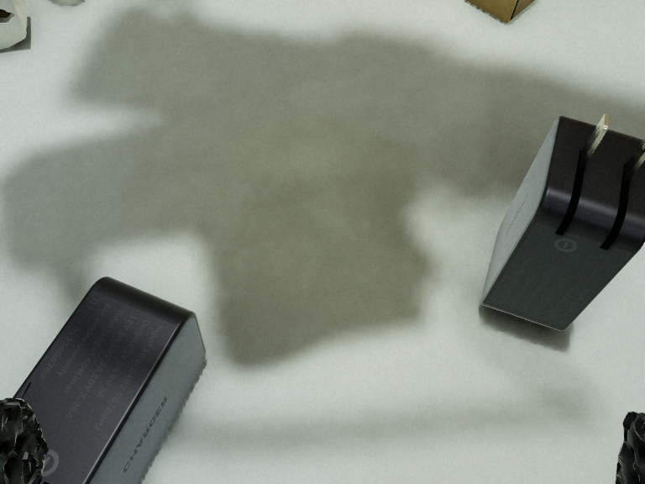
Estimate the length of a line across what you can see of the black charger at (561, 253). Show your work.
Real span ≈ 6.9 cm
Edges: (526, 320), (625, 133)
Apparent span = sqrt((625 - 526)^2 + (320 - 133)^2) = 212 px
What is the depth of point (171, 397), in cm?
18.5
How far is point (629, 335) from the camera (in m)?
0.222
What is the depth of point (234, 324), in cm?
21.6
